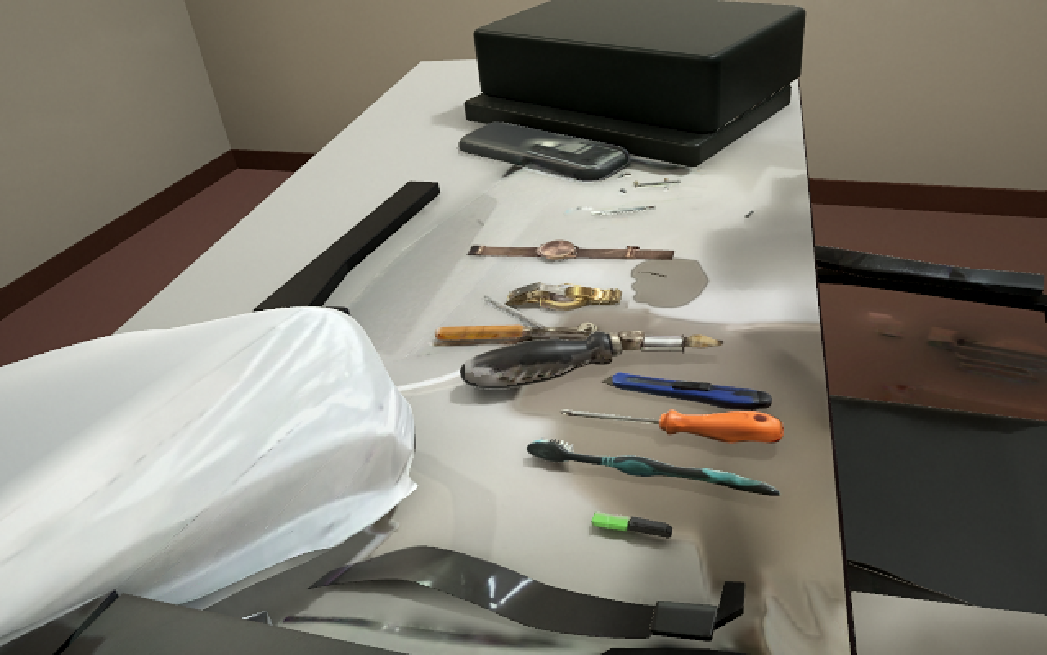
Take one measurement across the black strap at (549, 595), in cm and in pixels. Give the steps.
Physical span ≈ 26.5 cm
Endpoints: (330, 571), (737, 617)
Span in the image = √((737 − 330)² + (617 − 571)²) = 410 px
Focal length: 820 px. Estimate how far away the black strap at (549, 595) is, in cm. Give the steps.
Distance from the camera = focal length × physical span / span in the image = 820 × 26.5 / 410 = 53.0 cm
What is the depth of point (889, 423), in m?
1.054
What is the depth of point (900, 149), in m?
2.418
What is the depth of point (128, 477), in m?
0.494
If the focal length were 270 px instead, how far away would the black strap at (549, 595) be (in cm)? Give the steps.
Distance from the camera = focal length × physical span / span in the image = 270 × 26.5 / 410 = 17.5 cm
